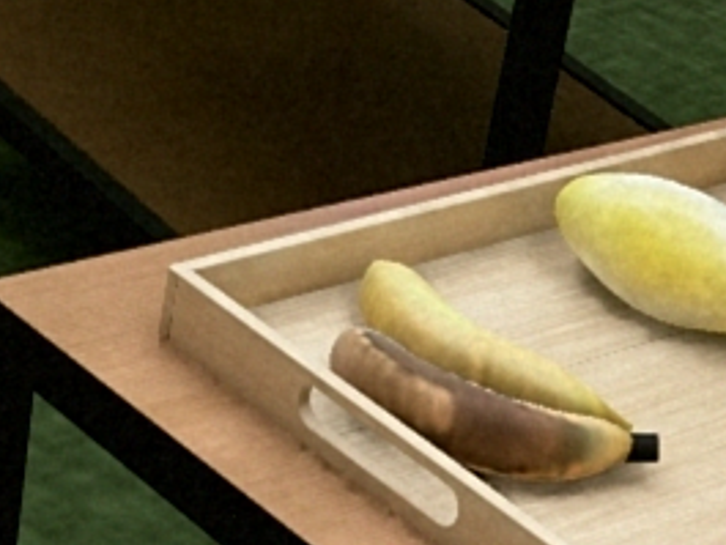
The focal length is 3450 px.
Question: I'd like the distance from the camera to the yellow mango located at 642,242.
Answer: 1.64 m

Question: How far apart, point to point, are point 108,151 and the yellow mango located at 642,242?
Answer: 0.86 m

Question: Depth-wise, point 499,34 or point 78,272: which comes first?
Answer: Point 78,272

Question: Distance of point 204,239 from camera < 1 m?
Answer: No

Question: From where this photo was taken, how far away is point 67,354?
Answer: 1.55 m

Question: From where this photo was taken, how far away is point 313,349?
Answer: 1.58 m

Question: So how far away from us is point 349,508 in this picture?
Answer: 1.48 m

